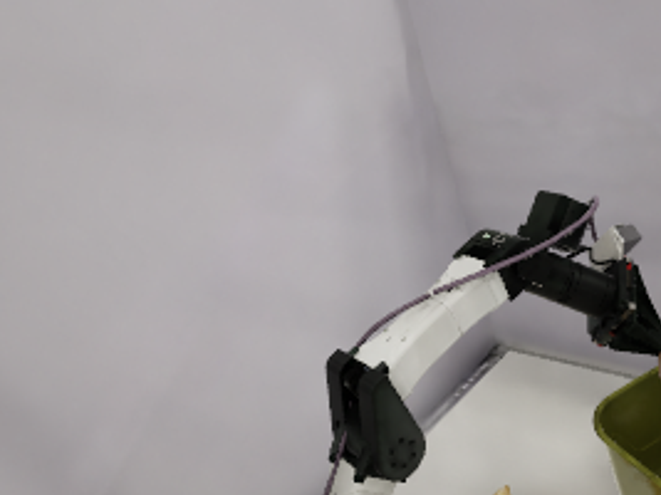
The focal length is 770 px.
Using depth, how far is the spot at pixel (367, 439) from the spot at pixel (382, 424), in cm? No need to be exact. 3 centimeters
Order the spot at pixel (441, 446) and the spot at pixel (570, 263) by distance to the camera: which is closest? the spot at pixel (570, 263)
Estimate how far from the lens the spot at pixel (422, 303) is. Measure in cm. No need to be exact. 85 centimeters
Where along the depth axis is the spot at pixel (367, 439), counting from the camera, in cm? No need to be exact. 80 centimeters
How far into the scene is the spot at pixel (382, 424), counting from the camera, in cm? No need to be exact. 78 centimeters
